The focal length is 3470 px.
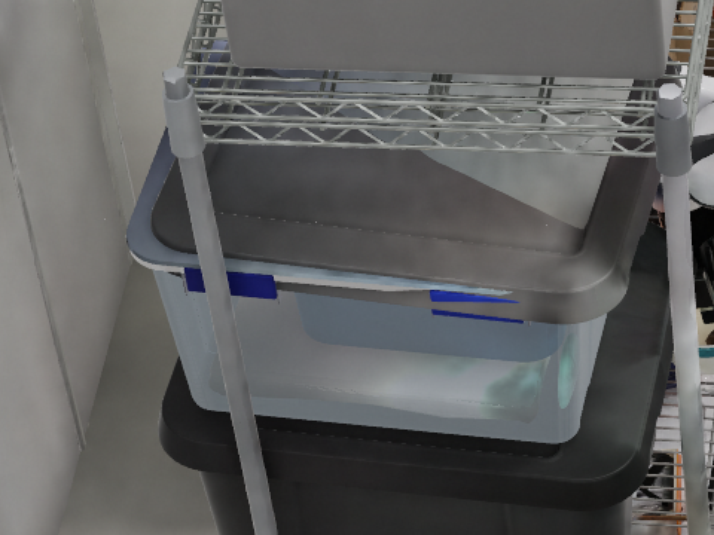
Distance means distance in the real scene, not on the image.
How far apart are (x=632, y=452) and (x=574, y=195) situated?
312mm

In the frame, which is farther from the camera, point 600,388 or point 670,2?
point 600,388

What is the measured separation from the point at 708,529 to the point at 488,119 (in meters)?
0.521

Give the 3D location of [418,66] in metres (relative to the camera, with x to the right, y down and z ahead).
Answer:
(0.063, -0.205, 3.526)

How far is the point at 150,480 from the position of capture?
5.358 meters

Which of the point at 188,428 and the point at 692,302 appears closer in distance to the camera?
the point at 692,302

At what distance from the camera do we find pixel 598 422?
392.6 centimetres

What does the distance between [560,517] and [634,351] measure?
216 millimetres

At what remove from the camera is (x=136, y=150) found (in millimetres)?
5559

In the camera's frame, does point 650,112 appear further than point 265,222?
No

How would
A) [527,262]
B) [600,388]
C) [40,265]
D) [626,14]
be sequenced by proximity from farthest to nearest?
1. [40,265]
2. [600,388]
3. [527,262]
4. [626,14]

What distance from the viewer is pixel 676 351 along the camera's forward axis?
3676mm

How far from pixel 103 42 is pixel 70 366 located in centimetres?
51.0

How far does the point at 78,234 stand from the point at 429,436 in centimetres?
154.6

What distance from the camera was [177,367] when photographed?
13.283 ft

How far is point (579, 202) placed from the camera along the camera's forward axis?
377.9 cm

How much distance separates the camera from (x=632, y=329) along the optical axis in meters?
4.031

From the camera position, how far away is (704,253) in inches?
168.43

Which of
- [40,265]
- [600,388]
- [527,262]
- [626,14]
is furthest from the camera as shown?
[40,265]

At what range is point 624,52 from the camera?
11.369 ft

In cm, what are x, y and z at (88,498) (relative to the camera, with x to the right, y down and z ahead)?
(-41.4, 35.7, 534.6)

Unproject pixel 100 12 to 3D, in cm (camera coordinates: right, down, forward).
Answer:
(-39.7, -39.5, 536.2)

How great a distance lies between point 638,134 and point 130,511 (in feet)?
6.556
